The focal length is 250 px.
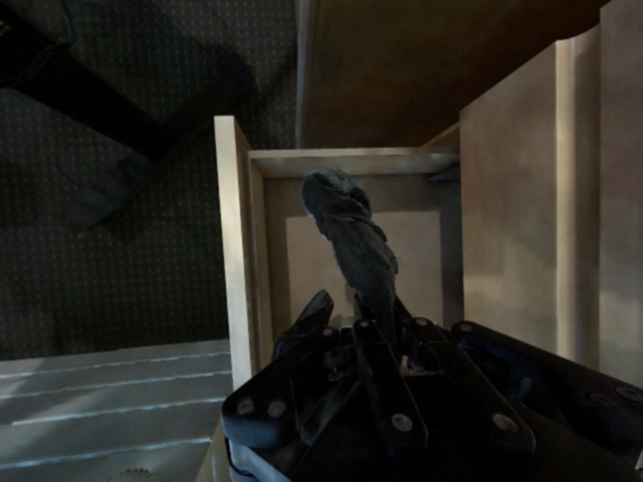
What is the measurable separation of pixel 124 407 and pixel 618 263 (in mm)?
568

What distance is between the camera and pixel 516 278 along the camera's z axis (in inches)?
7.57

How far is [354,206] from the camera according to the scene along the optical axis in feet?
0.569

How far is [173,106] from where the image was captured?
2.310ft

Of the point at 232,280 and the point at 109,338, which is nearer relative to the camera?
the point at 232,280

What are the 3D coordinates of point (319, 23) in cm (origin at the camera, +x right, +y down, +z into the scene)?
(-0.1, -20.7, 23.5)

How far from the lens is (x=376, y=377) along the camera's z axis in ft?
0.260

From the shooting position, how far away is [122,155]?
69.6 cm

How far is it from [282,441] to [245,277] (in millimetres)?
184

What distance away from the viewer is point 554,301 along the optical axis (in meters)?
0.165

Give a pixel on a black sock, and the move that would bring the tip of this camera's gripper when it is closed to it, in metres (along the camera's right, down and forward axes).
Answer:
(351, 230), offset (-0.018, -0.051, -0.015)

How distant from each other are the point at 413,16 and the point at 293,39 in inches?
25.70

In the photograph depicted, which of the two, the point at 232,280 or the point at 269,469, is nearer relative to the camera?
the point at 269,469

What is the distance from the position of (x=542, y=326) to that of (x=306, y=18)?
13.24 inches

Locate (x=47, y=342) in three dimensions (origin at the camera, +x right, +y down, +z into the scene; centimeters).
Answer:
(-77.3, 28.8, 69.6)

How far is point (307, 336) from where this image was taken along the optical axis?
0.366ft

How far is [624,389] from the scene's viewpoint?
0.074 metres

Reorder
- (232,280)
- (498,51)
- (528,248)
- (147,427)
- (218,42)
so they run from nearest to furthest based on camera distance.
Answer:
(528,248) < (232,280) < (498,51) < (147,427) < (218,42)
